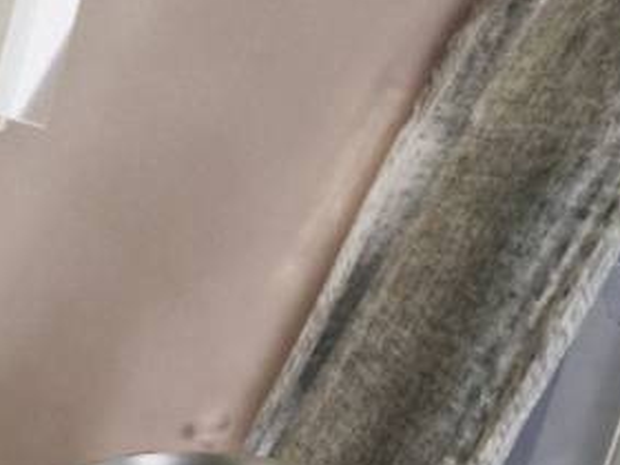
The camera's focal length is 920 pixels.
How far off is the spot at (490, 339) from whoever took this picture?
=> Its depth is about 8.5 inches.
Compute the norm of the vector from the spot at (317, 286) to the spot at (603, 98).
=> Roughly 3.9 inches.
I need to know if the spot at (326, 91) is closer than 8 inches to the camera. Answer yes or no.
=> no
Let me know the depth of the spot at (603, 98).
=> Maybe 8.8 inches.
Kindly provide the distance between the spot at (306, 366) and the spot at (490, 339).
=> Estimated: 3.0 inches.
